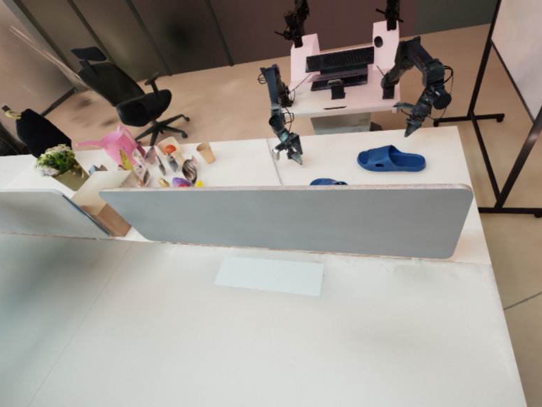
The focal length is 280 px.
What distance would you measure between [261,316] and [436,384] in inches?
20.43

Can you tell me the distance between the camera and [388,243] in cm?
85.6

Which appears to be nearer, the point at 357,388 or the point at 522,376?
the point at 357,388

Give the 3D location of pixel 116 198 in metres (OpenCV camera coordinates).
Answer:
(-0.558, -0.019, 1.068)

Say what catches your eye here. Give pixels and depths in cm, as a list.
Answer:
- keyboard [325, 59]: 183.2 cm
- potted plant [57, 169]: 163.2 cm
- whiteboard [540, 30]: 116.1 cm
- blue slipper [385, 154]: 113.9 cm

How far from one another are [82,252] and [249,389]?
1.064m

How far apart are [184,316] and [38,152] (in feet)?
5.106

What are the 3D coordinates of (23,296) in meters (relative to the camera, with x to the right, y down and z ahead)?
(-1.083, 0.409, 1.323)

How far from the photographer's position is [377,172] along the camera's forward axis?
1188 millimetres

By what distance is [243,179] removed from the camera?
4.644ft

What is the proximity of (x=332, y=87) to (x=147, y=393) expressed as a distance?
1.623m

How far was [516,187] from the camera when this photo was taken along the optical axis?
174.1 centimetres

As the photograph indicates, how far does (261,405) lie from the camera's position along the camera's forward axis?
0.771 meters

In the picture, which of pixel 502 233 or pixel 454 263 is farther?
pixel 502 233

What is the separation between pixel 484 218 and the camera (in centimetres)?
167.3

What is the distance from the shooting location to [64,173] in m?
1.676

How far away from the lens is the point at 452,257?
86.5 centimetres

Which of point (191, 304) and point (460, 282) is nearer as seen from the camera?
point (460, 282)
